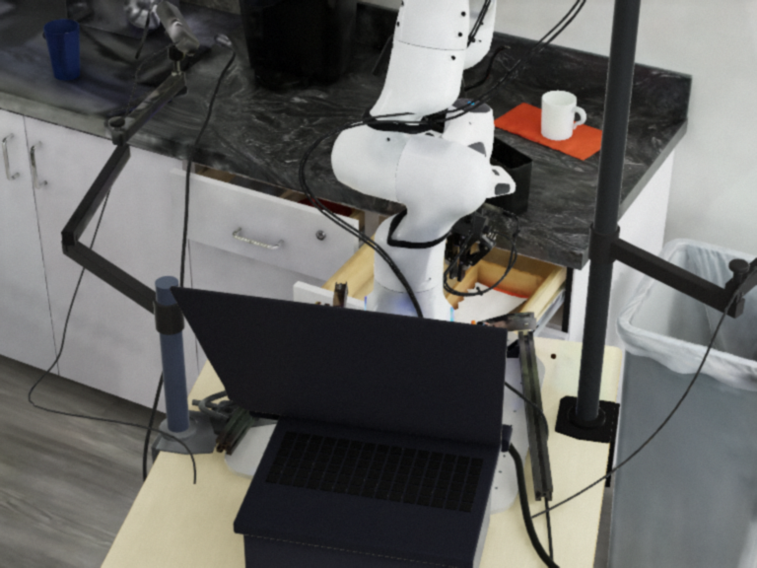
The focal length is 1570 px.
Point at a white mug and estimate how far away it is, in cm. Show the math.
Position in the image: (557, 101)
Endpoints: (563, 90), (563, 139)
Span in pixels = 139 - 90 = 49 px
Physical span ≈ 10.5 cm
Depth = focal length · physical span / span in pixels = 1570 · 10.5 / 49 = 336.4 cm
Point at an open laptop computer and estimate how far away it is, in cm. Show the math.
Position in the image: (378, 474)
Endpoints: (317, 546), (347, 307)
Span in pixels = √((347 - 317)² + (546 - 307)²) = 241 px
Physical span ≈ 32.3 cm
Depth = focal length · physical span / span in pixels = 1570 · 32.3 / 241 = 210.4 cm
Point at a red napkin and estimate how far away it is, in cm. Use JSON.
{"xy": [582, 138], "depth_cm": 330.2}
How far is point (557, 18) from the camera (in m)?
3.42
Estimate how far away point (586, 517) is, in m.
2.30
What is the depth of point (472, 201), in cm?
233.8
